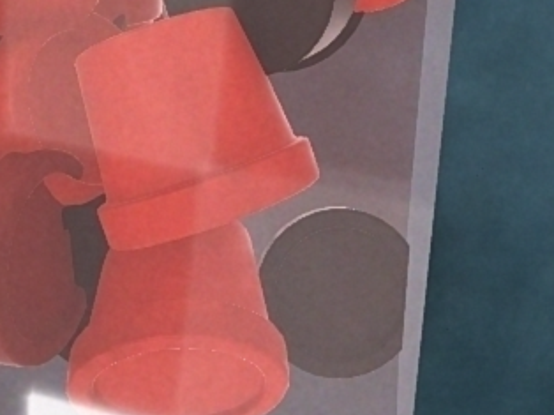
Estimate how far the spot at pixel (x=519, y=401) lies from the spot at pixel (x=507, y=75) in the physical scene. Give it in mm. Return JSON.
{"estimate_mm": 82}
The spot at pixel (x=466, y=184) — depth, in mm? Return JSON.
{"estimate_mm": 151}
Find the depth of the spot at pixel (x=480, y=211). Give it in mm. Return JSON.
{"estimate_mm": 152}
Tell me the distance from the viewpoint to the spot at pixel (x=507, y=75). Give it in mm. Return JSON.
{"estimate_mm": 139}
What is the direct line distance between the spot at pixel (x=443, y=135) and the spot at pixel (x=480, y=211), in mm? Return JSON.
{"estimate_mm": 20}
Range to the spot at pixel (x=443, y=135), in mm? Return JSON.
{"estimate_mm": 147}
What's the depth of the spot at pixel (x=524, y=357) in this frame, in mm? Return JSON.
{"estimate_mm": 165}
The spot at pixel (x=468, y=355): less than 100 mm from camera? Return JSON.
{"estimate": false}
